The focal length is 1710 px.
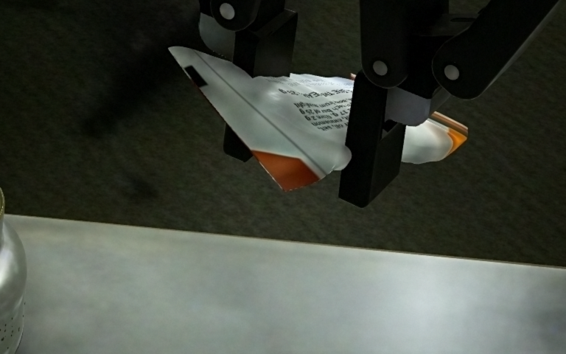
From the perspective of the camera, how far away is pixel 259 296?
0.683m

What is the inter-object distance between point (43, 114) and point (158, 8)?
24.4cm

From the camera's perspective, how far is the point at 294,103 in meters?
0.435

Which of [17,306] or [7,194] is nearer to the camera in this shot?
[17,306]

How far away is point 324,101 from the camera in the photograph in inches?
17.66

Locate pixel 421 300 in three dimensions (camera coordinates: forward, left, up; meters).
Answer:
(0.698, -0.057, -0.050)

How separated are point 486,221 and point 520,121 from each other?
0.617ft

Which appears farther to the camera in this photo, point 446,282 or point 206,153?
point 206,153

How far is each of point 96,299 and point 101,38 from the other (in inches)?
41.30

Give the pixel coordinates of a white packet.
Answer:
(270, 113)

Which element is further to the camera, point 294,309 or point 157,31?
point 157,31

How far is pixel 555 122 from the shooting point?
5.602 ft

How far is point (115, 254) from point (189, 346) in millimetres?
60

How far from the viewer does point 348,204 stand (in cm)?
152.9

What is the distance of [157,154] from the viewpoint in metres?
1.543

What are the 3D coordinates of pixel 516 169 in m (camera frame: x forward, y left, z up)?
(1.623, -0.221, 0.007)

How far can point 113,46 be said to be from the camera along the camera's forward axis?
168.4 cm

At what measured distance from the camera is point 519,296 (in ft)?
2.336
